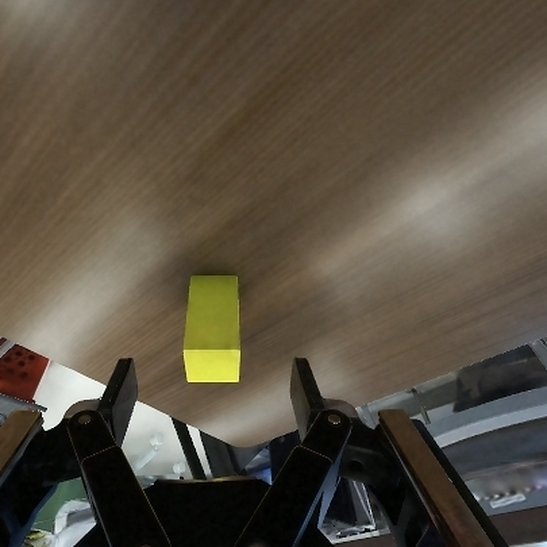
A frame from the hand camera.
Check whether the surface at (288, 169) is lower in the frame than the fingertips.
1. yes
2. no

2

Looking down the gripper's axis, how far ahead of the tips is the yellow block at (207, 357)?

8 millimetres

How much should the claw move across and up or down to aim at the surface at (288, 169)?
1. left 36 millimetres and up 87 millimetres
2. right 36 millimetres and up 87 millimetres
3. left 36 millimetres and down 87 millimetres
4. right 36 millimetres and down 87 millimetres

2

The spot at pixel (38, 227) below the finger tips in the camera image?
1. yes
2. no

2

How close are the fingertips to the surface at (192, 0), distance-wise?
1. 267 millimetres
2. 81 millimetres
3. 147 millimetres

3

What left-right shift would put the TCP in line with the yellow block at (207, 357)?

left 4 millimetres

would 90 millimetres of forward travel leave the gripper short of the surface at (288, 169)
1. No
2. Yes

1

